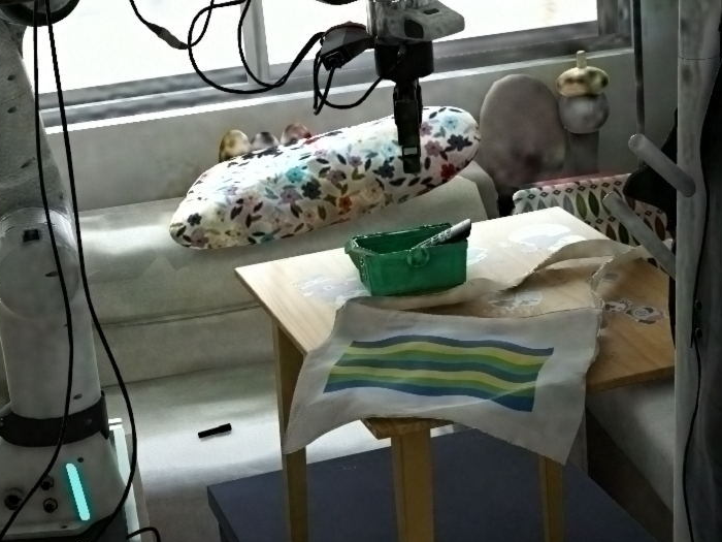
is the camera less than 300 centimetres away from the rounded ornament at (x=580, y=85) no
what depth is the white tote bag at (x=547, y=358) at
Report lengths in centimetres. approx. 210 centimetres
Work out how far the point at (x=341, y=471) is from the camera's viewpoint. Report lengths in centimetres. approx. 306 centimetres
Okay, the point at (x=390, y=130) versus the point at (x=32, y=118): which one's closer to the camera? the point at (x=32, y=118)
